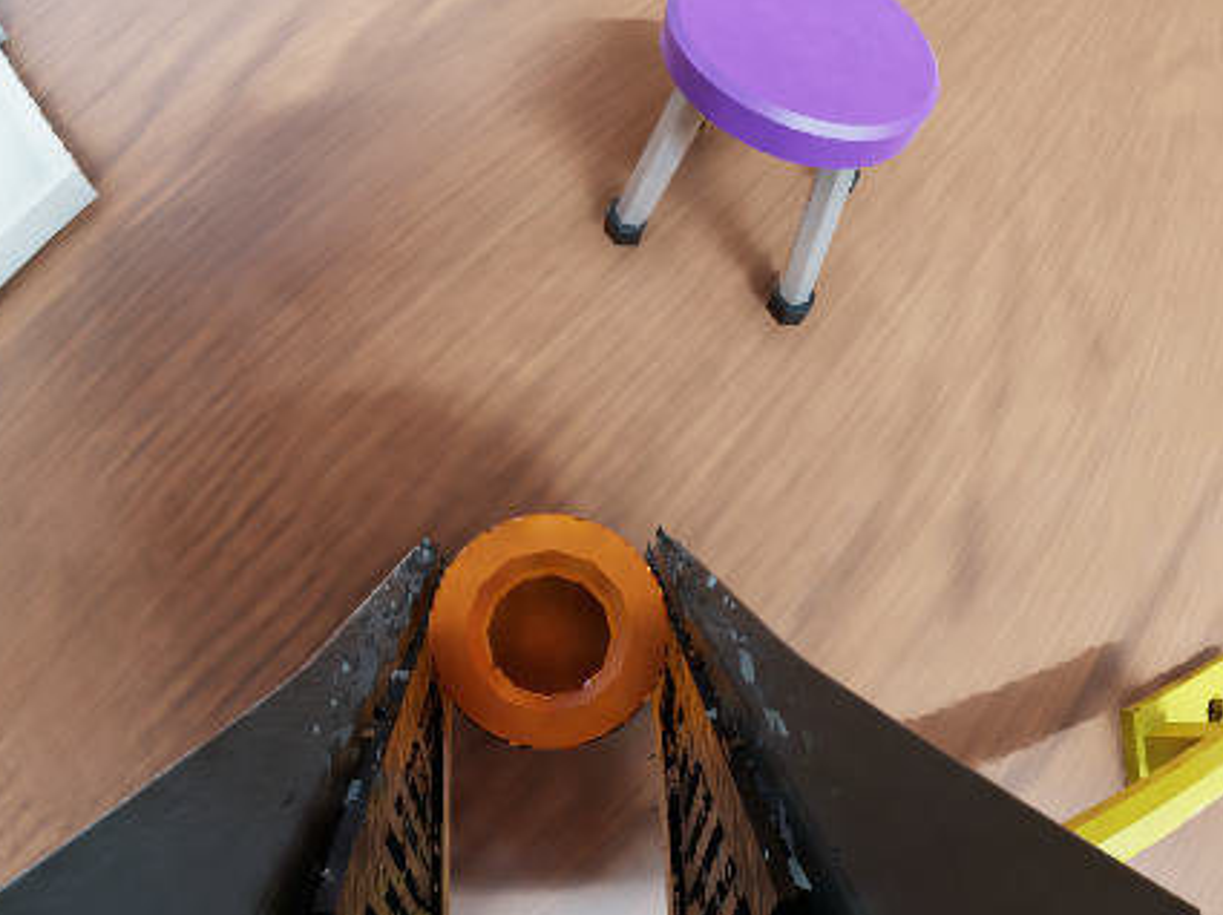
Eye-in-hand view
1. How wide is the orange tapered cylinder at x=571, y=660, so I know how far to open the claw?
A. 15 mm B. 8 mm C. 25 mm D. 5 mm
C
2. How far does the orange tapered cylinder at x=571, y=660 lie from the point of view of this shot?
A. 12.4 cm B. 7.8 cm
B
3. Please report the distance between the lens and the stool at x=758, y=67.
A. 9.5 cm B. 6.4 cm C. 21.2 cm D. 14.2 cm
A
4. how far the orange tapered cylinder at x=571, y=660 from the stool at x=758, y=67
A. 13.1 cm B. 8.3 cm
B
